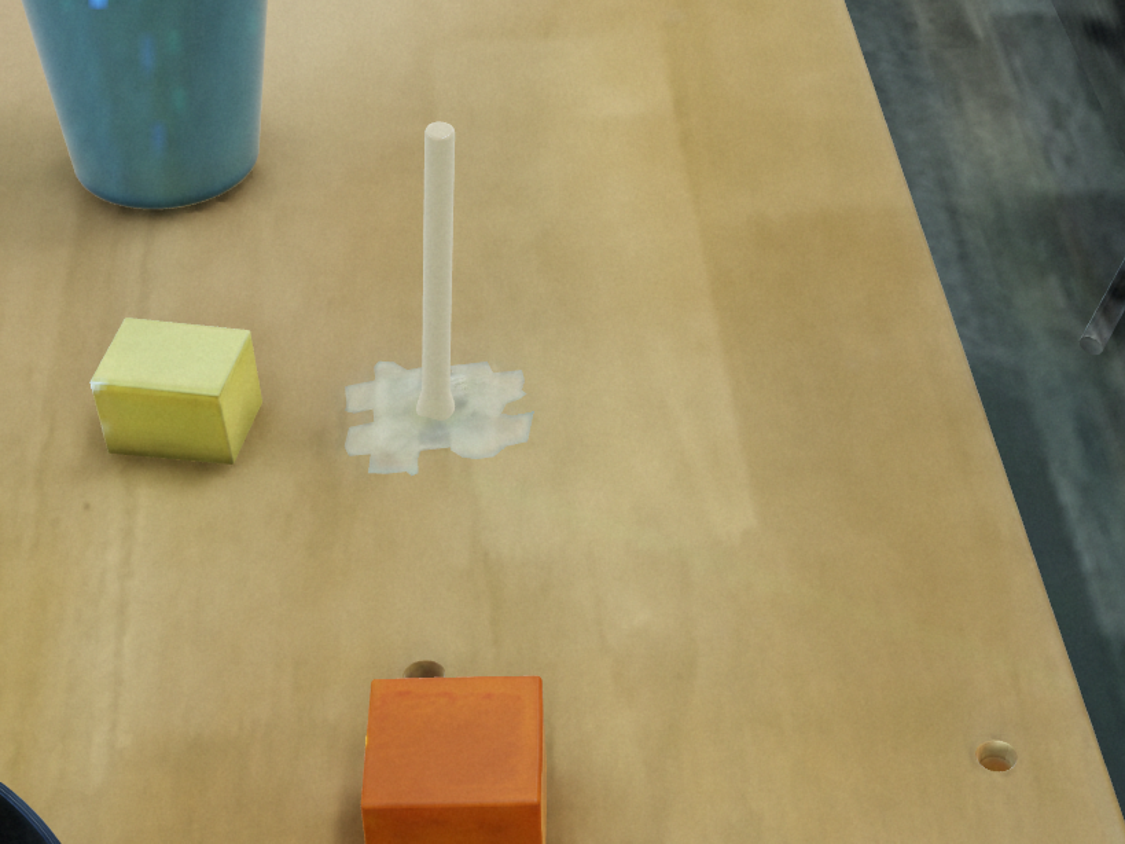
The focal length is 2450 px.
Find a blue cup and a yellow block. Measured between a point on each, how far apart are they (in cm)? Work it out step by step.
Blue cup: at (165, 91), depth ≈ 70.8 cm
Yellow block: at (175, 369), depth ≈ 62.3 cm
Offset across the image ≈ 7.5 cm
Depth offset = 70.8 − 62.3 = 8.5 cm
Straight-line distance = √(offset across the image² + depth offset²) = √(7.5² + 8.5²) = 11.3 cm
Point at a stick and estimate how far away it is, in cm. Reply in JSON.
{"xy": [437, 358], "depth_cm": 63.5}
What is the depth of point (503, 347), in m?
0.679
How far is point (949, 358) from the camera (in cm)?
67.6
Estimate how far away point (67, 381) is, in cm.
66.4
